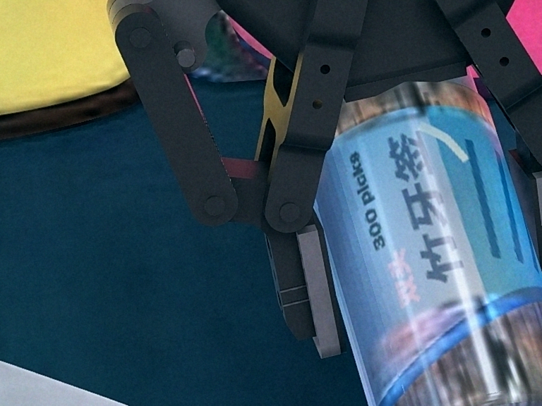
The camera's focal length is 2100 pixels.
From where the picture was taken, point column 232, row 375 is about 61.4 cm away.
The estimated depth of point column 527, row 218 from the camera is 54.5 cm.
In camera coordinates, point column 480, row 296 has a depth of 50.8 cm.
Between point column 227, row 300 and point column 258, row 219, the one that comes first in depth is point column 258, row 219.
